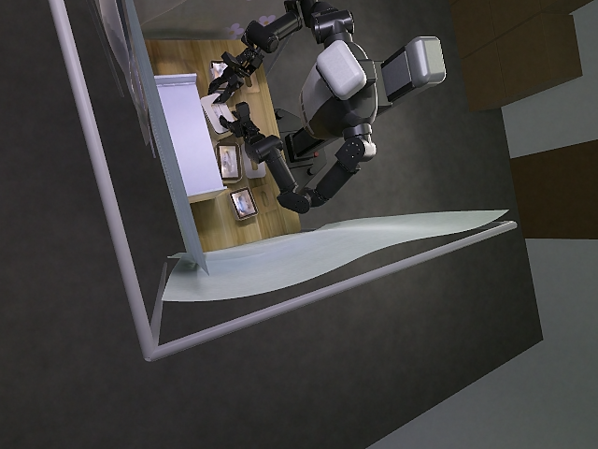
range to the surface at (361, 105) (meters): 1.09
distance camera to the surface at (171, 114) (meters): 1.11
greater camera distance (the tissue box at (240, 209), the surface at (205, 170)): tissue box at (240, 209)
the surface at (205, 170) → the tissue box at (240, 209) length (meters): 0.35
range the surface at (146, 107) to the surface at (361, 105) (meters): 0.93
